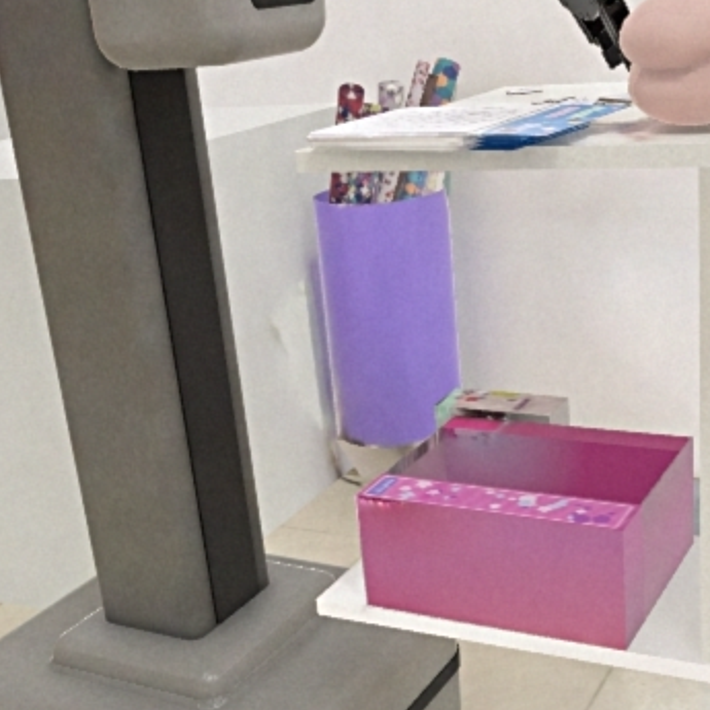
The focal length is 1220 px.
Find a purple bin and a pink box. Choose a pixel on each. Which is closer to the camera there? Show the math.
Purple bin: at (379, 324), depth ≈ 258.4 cm
Pink box: at (550, 558), depth ≈ 103.3 cm
Compare the depths: 103.3 < 258.4
Answer: pink box
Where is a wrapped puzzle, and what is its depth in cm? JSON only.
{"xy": [517, 122], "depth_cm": 85.3}
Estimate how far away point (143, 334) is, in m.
1.378
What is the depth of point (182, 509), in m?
1.459
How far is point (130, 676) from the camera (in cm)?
149.1
